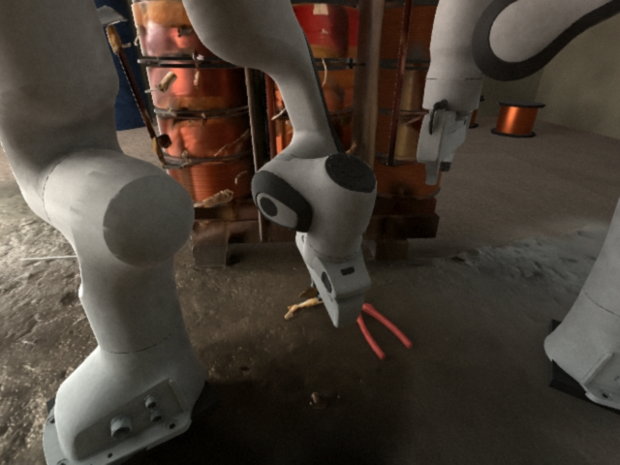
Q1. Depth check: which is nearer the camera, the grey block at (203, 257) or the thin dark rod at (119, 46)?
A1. thin dark rod

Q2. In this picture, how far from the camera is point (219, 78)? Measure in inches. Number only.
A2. 27.7

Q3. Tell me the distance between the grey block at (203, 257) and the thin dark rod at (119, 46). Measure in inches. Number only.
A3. 19.1

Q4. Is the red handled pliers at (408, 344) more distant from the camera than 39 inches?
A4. nope

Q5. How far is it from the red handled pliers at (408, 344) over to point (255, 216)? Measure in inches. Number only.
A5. 18.6

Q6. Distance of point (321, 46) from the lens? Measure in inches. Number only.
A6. 26.5

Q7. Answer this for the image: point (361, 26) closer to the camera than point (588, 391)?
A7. nope

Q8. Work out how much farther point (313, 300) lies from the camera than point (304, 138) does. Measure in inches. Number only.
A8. 9.1

